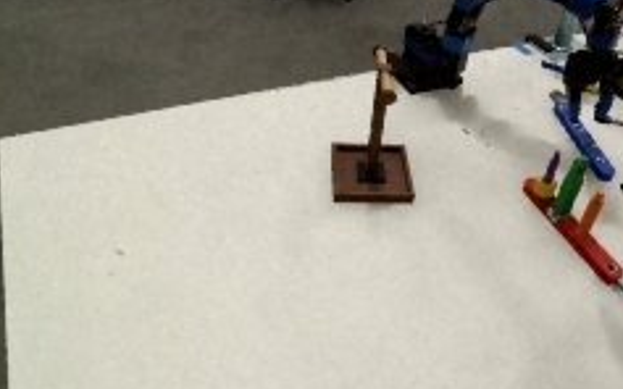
Straight-line distance, the perch seen at (x=369, y=161) to the green bar seen at (x=576, y=174)? 9.7 in.
Give the depth of the green bar seen at (x=576, y=174) relative to the camera. 25.1 in.
What's the difference between how far the blue bar seen at (x=576, y=132) is and how far the red bar seen at (x=566, y=227) is from the camera? 5.5 in.
